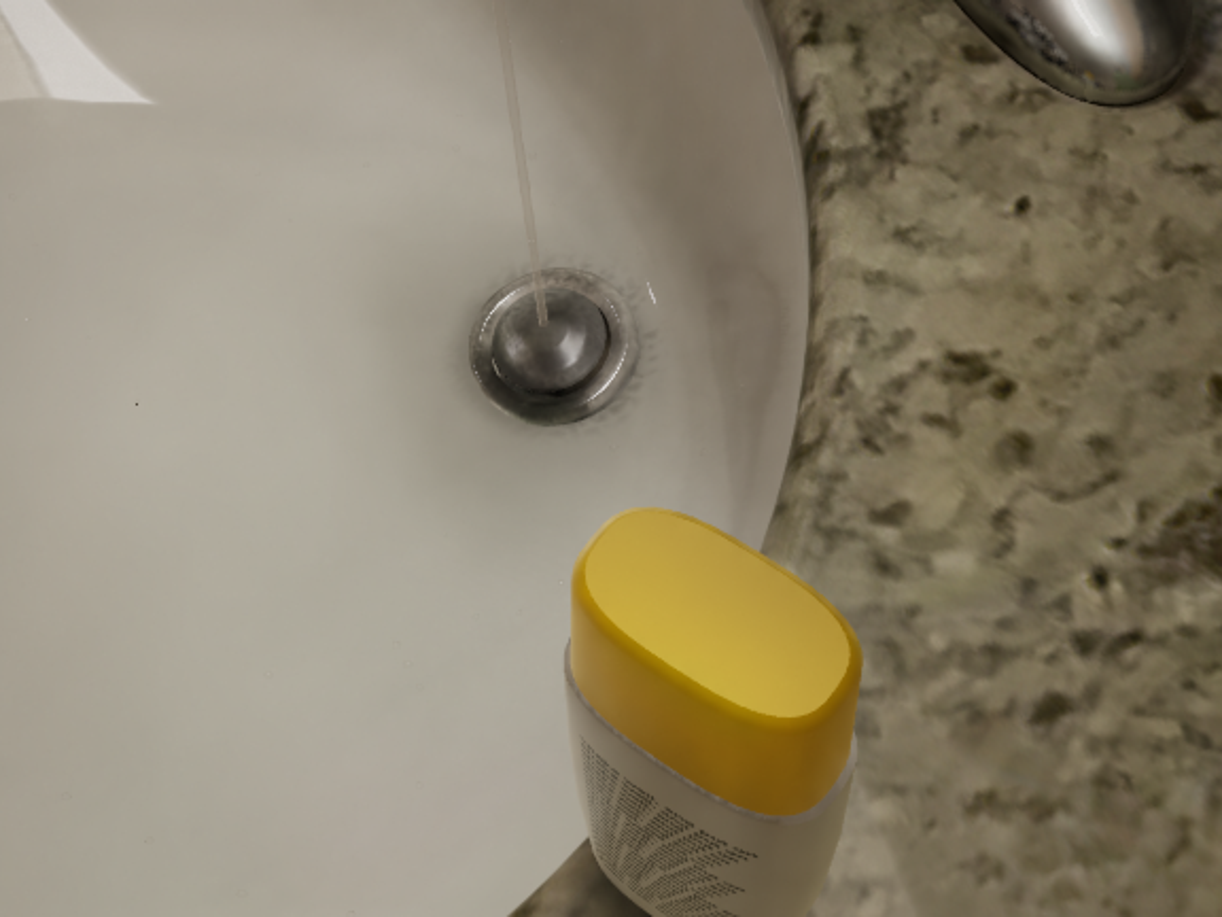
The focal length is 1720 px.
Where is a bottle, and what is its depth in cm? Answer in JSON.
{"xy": [741, 862], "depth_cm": 22.6}
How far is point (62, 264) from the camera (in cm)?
53.1
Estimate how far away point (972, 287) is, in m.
0.342
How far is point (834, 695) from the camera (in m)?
0.184
